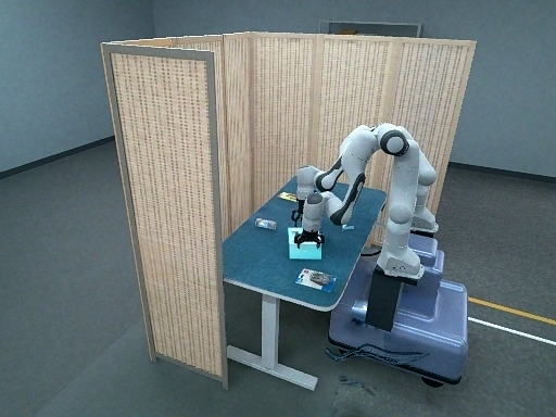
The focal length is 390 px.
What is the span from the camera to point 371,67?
2.831 meters

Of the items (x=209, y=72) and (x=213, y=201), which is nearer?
(x=209, y=72)

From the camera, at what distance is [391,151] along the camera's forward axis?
1.577 meters

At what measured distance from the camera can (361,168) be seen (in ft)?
5.450

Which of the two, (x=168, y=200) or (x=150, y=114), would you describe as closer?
(x=150, y=114)

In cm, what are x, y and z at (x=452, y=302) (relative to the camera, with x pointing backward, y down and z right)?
(-226.8, 54.8, 101.7)

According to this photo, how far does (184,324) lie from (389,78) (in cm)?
218.1

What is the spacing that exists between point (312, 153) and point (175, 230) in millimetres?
1694

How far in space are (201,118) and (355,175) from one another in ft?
2.222

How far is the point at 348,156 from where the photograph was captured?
1.662m

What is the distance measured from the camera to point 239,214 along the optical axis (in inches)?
123.98

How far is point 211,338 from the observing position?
6.562 ft

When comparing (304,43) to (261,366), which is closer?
(261,366)

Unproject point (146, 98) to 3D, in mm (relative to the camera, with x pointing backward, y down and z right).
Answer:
(-1551, -440, -527)

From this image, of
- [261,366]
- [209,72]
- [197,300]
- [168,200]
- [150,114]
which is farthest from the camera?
[261,366]

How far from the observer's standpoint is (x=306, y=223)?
1.765 m

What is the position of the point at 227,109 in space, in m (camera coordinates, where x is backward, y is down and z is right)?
(-2.566, -0.656, -0.333)

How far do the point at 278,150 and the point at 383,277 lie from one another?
1.619 metres

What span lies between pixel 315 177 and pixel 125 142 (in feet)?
3.058

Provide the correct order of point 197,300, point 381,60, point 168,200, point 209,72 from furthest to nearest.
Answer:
point 381,60
point 197,300
point 168,200
point 209,72

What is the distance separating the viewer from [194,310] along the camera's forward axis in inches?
77.15

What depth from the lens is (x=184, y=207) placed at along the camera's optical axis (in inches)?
67.20

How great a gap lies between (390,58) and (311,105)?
0.660 meters
